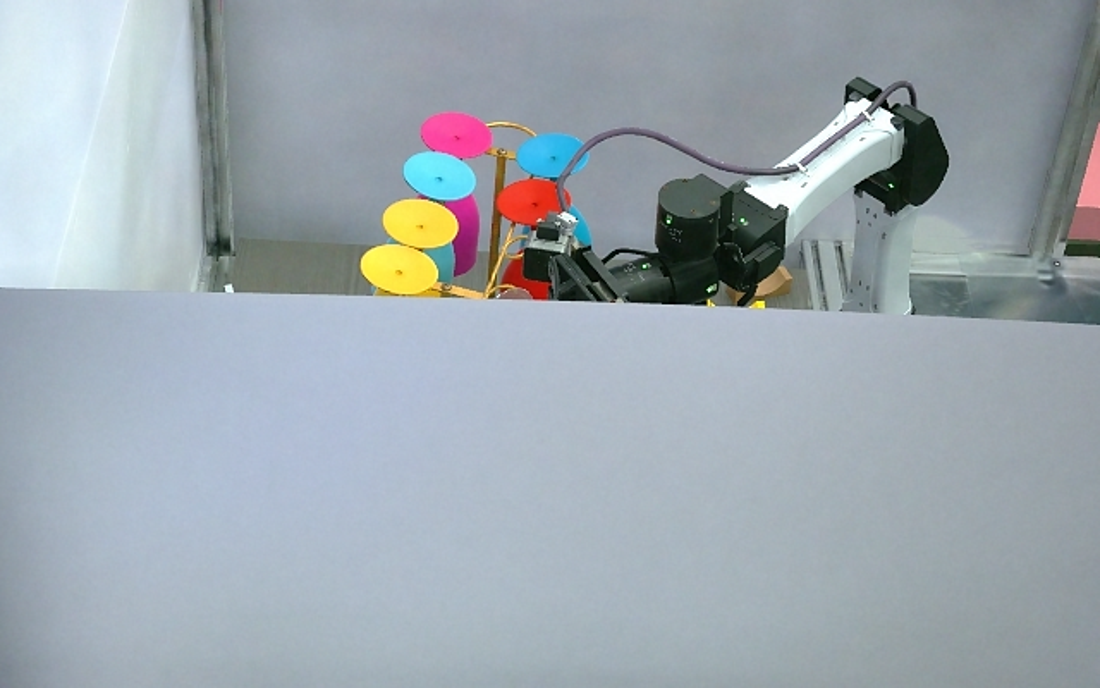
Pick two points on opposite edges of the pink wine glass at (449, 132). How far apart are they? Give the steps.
Actual span ≈ 7.5 cm
Endpoints: (423, 125), (491, 144)
Span in the image = sqrt((491 - 423)^2 + (144 - 125)^2) = 71 px
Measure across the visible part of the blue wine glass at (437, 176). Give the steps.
Actual span ≈ 7.6 cm
Endpoints: (405, 160), (470, 192)
Span in the image = sqrt((470 - 405)^2 + (192 - 160)^2) = 72 px
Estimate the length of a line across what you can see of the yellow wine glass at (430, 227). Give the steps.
Actual span ≈ 7.6 cm
Endpoints: (385, 211), (455, 237)
Span in the image = sqrt((455 - 385)^2 + (237 - 211)^2) = 75 px
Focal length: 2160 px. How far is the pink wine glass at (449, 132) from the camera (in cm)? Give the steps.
Distance from the camera = focal length * actual span / span in the image = 2160 * 7.5 / 71 = 228.2 cm
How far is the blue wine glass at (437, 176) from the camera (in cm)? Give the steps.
Distance from the camera = focal length * actual span / span in the image = 2160 * 7.6 / 72 = 228.0 cm
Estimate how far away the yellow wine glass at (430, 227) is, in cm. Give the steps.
Distance from the camera = focal length * actual span / span in the image = 2160 * 7.6 / 75 = 218.9 cm
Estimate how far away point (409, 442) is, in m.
1.242
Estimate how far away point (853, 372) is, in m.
1.213
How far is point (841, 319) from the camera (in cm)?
118.9
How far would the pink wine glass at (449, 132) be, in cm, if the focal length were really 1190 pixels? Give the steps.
Distance from the camera = focal length * actual span / span in the image = 1190 * 7.5 / 71 = 125.7 cm
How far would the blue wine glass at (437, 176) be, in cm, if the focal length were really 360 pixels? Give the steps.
Distance from the camera = focal length * actual span / span in the image = 360 * 7.6 / 72 = 38.0 cm
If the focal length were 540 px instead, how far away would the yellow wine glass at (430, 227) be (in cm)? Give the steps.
Distance from the camera = focal length * actual span / span in the image = 540 * 7.6 / 75 = 54.7 cm
